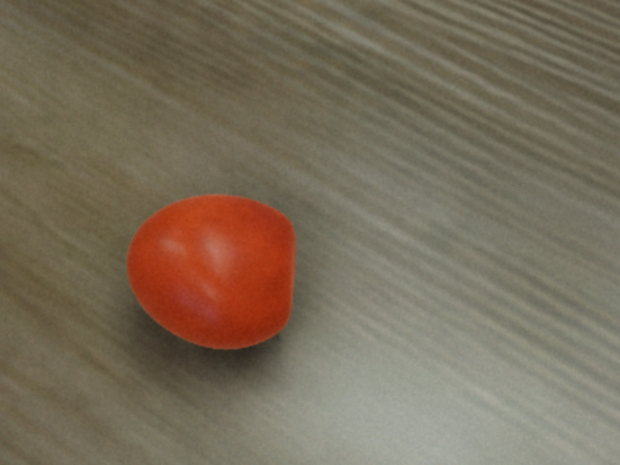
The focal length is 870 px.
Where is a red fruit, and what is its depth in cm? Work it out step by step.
Location: (174, 265)
Edges: (126, 271), (295, 271)
Span in the image = 295 - 126 = 169 px
Actual span ≈ 4.0 cm
Distance = focal length · actual span / span in the image = 870 · 4.0 / 169 = 20.6 cm
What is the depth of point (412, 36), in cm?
26.1
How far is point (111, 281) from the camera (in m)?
0.23
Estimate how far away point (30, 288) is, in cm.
23.5
